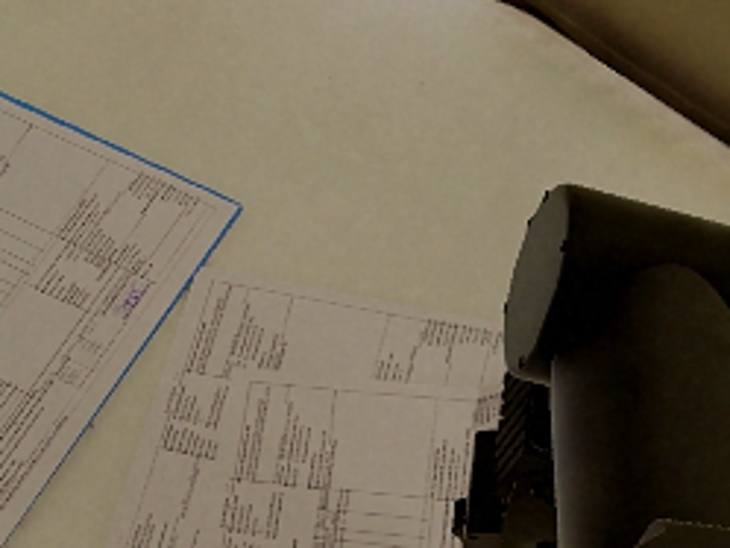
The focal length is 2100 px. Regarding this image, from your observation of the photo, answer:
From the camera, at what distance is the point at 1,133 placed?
131.8 centimetres

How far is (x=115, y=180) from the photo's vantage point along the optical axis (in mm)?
1296

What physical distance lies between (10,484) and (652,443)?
56.4 cm

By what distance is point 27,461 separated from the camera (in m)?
1.195

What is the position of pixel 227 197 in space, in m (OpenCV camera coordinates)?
(-0.085, -0.047, 1.290)

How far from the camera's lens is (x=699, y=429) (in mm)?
718

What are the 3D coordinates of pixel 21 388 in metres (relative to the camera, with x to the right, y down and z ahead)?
(-0.200, 0.067, 1.220)

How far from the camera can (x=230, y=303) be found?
1.250 metres

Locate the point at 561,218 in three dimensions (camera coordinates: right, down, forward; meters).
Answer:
(0.074, -0.021, 0.801)

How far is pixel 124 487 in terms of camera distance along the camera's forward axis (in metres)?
1.187

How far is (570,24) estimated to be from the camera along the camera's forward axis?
137.6 cm

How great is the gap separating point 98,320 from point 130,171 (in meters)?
0.108

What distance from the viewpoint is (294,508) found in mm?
1177

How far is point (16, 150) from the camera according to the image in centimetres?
131.1
